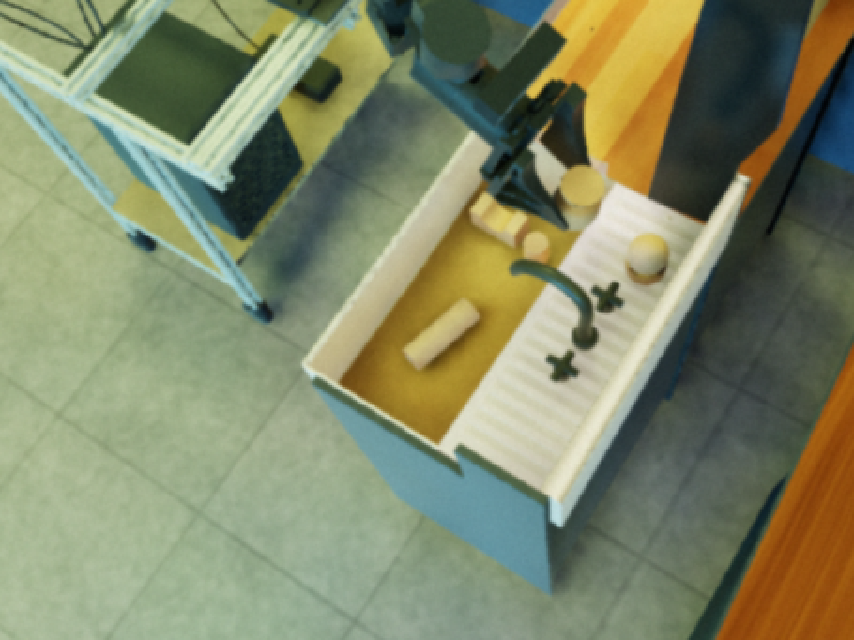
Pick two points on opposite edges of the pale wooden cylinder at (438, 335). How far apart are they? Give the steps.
Actual size ≈ 9.2 cm
Opposite edges: (409, 361), (473, 306)
Size in pixels = sqrt((473 - 409)^2 + (361 - 306)^2) = 84 px
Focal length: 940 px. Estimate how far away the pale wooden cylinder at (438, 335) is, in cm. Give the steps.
Depth = focal length * actual size / size in pixels = 940 * 9.2 / 84 = 103.0 cm
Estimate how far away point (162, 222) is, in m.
1.45
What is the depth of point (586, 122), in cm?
100.9
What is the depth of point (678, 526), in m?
1.38
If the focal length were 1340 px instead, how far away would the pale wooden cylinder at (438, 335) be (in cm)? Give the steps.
Depth = focal length * actual size / size in pixels = 1340 * 9.2 / 84 = 146.8 cm
